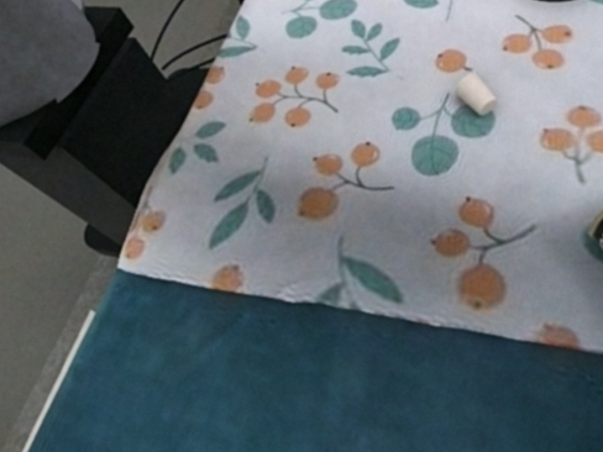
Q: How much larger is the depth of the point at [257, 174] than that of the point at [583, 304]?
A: 103 millimeters
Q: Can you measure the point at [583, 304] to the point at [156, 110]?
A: 462 millimeters
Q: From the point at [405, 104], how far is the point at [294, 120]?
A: 90 millimeters
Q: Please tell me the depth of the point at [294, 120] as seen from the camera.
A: 386 millimeters
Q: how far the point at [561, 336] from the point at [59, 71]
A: 445 millimeters
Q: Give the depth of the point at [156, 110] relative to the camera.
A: 548 millimeters
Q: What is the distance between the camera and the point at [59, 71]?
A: 437 millimeters
